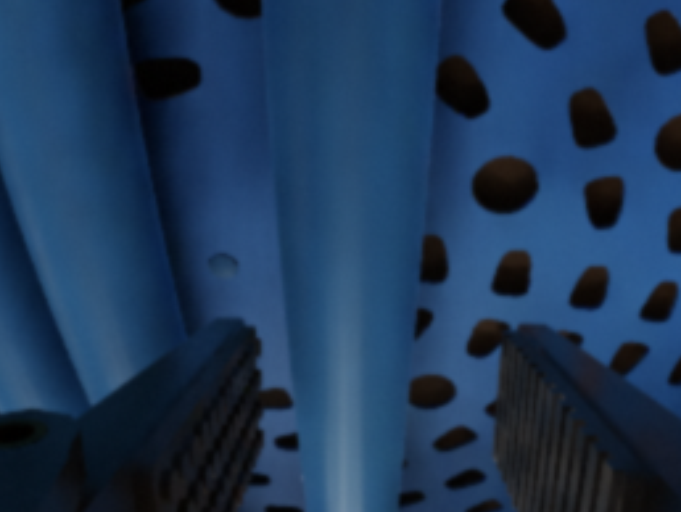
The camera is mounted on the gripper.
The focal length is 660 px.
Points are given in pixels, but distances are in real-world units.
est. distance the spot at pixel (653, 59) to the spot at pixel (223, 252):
79 millimeters
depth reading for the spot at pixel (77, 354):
104 millimeters
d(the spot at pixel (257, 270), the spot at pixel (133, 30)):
48 millimeters
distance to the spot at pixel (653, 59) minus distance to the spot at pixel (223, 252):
-23 millimeters
